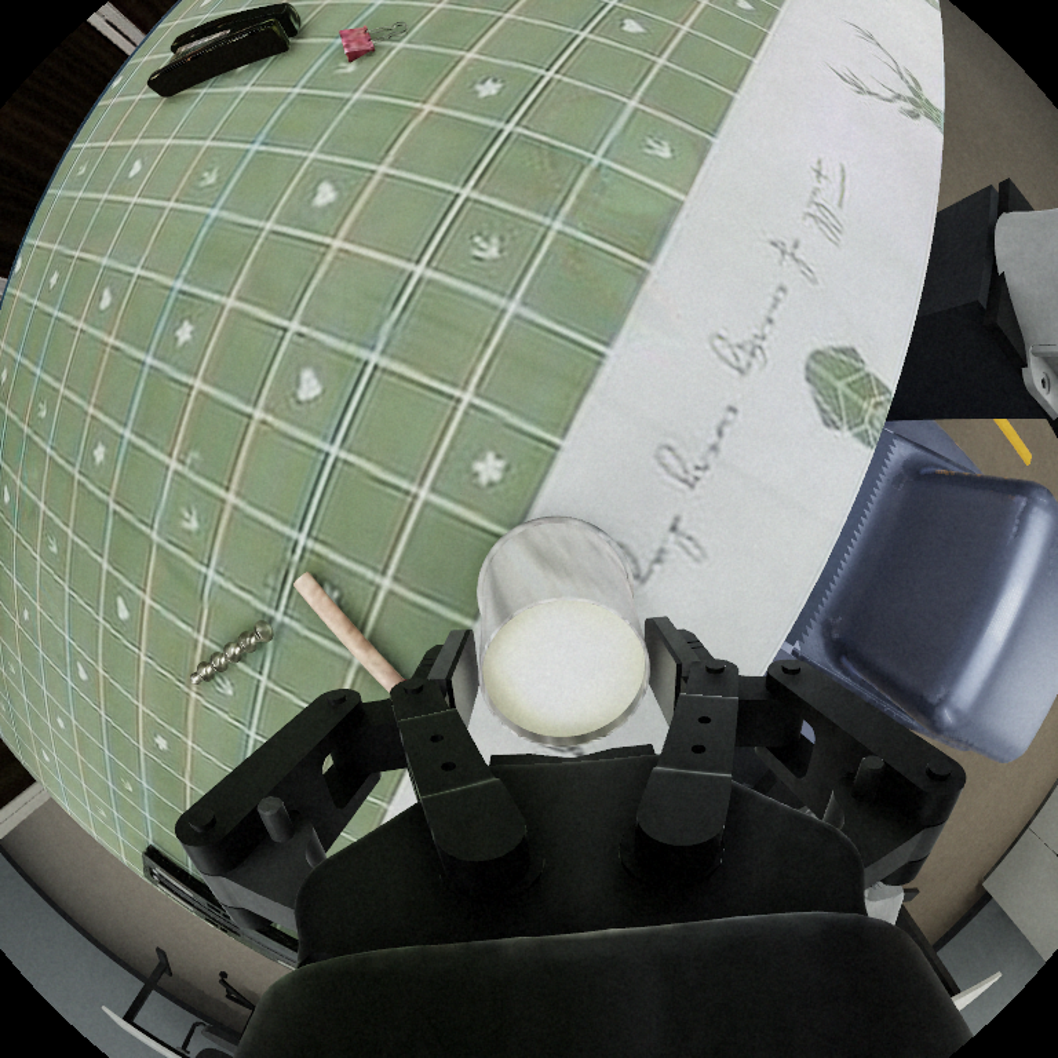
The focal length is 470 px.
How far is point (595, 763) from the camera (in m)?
0.075
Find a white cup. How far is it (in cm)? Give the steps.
Position in the image: (564, 652)
Opposite edges: (481, 633), (641, 630)
Apparent size = √((641 - 481)² + (633 - 630)²) = 160 px
Physical size ≈ 4.9 cm
Depth = focal length · physical size / apparent size = 470 · 4.9 / 160 = 14.4 cm
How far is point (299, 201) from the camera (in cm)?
18.5
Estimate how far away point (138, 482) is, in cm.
21.3
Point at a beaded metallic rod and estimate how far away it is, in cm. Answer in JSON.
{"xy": [233, 649], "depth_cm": 21.9}
